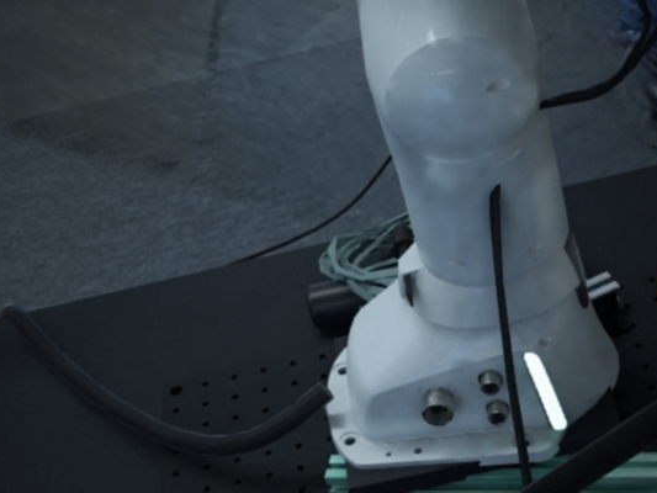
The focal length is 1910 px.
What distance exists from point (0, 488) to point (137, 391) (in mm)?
143

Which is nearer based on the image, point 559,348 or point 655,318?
point 559,348

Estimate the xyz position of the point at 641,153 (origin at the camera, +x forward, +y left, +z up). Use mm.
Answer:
(3014, -493, 147)

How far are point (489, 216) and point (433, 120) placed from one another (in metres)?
0.141

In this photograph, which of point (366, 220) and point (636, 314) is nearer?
point (636, 314)

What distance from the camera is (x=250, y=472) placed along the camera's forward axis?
1.506m

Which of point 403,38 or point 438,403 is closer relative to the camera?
point 403,38

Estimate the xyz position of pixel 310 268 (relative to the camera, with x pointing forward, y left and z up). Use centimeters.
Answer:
(171.6, 1.7, -1.9)

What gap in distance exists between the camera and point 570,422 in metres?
1.403

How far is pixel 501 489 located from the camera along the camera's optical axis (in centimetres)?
140.9

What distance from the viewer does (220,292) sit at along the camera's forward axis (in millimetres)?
1720

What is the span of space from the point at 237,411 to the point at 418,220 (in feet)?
1.026

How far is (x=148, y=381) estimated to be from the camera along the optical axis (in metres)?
1.646

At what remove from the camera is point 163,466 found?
60.51 inches

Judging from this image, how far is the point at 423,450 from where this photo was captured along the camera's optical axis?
141.4 cm

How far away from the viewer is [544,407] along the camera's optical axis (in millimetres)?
1426

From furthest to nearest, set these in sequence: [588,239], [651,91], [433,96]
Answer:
1. [651,91]
2. [588,239]
3. [433,96]

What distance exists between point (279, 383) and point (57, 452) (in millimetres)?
196

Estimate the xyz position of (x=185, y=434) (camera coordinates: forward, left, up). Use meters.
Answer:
(1.514, 0.113, -0.149)

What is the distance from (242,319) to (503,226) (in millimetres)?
430

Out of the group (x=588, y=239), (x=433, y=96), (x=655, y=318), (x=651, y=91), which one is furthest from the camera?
(x=651, y=91)

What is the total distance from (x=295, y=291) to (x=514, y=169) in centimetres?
45.8

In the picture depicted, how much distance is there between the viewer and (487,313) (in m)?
1.350
